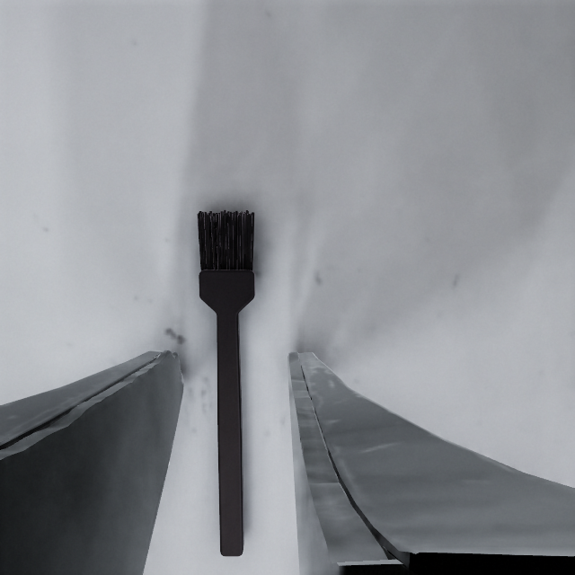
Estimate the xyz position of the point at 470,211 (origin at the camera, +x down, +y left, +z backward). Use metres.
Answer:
(-0.017, -0.040, -0.105)

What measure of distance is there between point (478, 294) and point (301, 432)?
0.244 feet

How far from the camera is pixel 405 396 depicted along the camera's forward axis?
0.365 ft

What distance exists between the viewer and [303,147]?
10.3 centimetres

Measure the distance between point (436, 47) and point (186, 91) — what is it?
5.3 centimetres

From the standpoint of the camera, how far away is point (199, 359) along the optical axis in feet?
0.360

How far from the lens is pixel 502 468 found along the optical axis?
3.5 cm

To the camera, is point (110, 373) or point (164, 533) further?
point (164, 533)

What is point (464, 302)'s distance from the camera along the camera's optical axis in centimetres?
10.8

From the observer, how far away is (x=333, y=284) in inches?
4.23

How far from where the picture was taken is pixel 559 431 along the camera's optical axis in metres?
0.113

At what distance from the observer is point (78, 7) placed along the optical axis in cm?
9.9

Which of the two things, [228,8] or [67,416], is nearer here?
[67,416]

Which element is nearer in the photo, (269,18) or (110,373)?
(110,373)

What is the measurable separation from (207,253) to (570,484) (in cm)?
10.2

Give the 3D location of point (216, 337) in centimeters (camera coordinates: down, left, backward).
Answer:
(1.1, 1.6, -10.9)

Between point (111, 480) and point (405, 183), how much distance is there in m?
0.080
